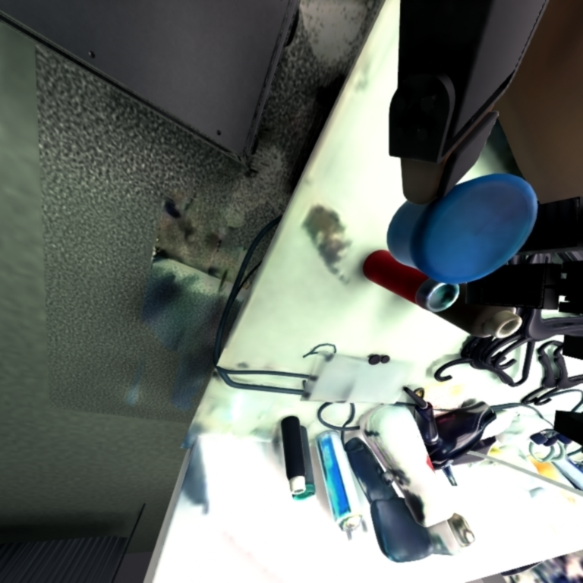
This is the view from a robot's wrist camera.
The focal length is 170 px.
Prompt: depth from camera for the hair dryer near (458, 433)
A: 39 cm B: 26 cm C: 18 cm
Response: A

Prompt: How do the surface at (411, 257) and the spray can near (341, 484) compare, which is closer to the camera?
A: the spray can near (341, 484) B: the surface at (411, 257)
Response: B

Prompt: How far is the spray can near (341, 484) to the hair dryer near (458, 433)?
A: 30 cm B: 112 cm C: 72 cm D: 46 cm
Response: A

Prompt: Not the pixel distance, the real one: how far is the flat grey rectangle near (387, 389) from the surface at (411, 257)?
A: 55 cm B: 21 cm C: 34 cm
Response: C

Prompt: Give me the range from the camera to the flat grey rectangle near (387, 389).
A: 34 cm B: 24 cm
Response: A

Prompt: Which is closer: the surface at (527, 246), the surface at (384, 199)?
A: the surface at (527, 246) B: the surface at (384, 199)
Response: A

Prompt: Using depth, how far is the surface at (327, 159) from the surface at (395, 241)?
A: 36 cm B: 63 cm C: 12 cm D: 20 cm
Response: C

